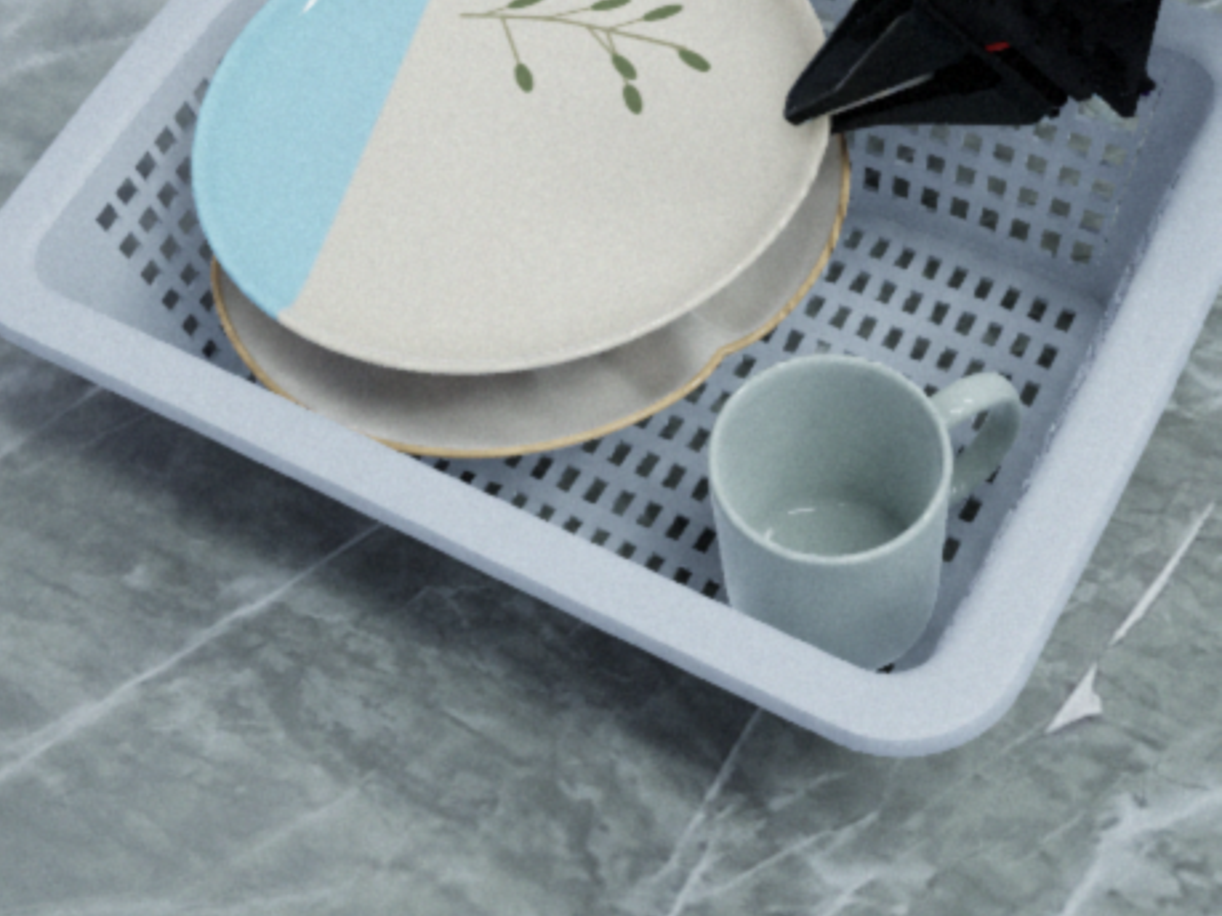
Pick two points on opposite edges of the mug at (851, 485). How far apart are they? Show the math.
Physical size ~ 7.4 cm
Opposite edges: (716, 419), (944, 530)
Size in the image = sqrt((944 - 716)**2 + (530 - 419)**2) = 254 px
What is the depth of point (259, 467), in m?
0.70
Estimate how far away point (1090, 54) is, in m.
0.56
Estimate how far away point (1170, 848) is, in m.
0.58
